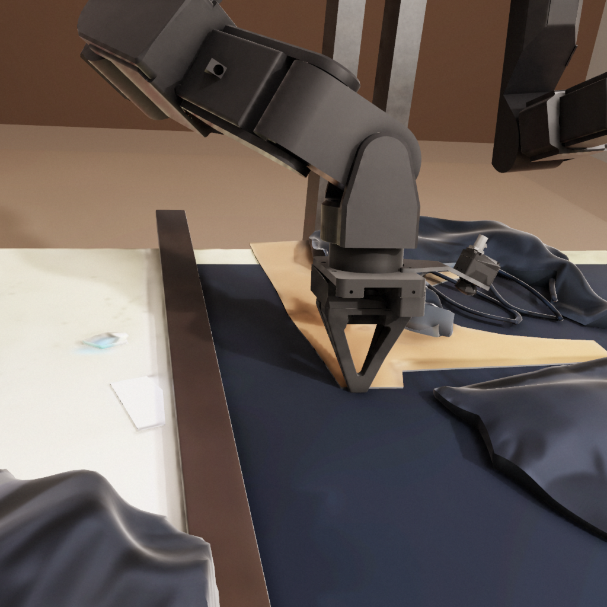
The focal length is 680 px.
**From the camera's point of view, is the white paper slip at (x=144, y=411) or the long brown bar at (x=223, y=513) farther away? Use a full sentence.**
Ranking the long brown bar at (x=223, y=513) and the white paper slip at (x=144, y=411) by depth, the farther comes out as the white paper slip.

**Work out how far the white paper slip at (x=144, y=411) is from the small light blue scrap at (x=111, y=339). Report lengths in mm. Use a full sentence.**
A straight line from the white paper slip at (x=144, y=411) to the small light blue scrap at (x=111, y=339) would be 102 mm long.

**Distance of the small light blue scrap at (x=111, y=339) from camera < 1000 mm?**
Yes

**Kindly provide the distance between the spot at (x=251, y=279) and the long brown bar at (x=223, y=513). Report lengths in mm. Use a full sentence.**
Taking depth into account, the spot at (x=251, y=279) and the long brown bar at (x=223, y=513) are 358 mm apart.

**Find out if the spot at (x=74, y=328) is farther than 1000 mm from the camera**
No

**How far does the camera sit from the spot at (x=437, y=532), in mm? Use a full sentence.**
The depth at the spot at (x=437, y=532) is 409 mm.

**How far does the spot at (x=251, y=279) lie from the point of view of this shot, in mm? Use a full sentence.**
The picture puts the spot at (x=251, y=279) at a depth of 719 mm.

